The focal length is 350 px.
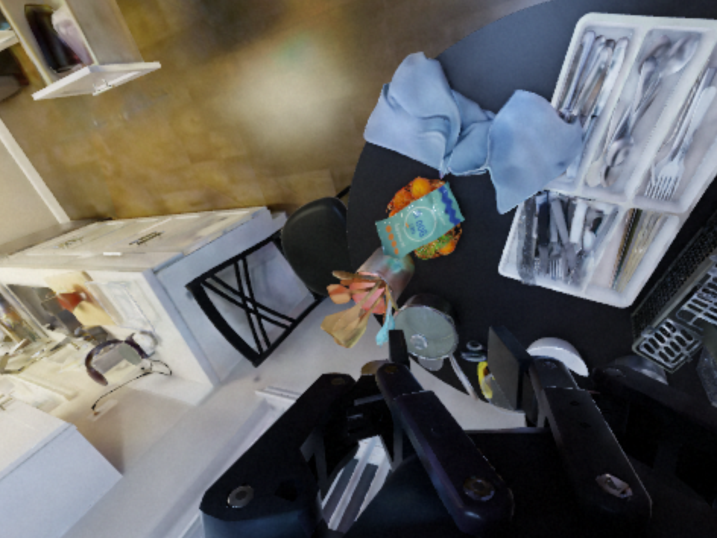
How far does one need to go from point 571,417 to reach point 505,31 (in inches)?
30.36

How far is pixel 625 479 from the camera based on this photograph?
6.2 cm

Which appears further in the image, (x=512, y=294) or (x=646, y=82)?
(x=512, y=294)

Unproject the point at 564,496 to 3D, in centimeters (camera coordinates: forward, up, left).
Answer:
(6.7, -4.7, -4.3)

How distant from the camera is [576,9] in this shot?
0.596m

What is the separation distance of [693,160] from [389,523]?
0.839m

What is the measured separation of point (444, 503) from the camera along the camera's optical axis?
65 millimetres

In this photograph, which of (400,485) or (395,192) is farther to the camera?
(395,192)

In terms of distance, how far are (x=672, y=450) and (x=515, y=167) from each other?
69.4 cm

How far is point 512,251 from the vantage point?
32.99 inches

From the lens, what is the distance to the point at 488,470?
67 millimetres

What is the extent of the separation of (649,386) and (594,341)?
92.9 centimetres

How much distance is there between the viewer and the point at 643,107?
60.1 centimetres

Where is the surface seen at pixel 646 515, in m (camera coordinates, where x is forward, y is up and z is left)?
(0.056, -0.044, -0.051)

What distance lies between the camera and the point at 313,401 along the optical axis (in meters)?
0.102

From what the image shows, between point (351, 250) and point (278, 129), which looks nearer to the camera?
point (351, 250)

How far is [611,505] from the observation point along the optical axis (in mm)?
57
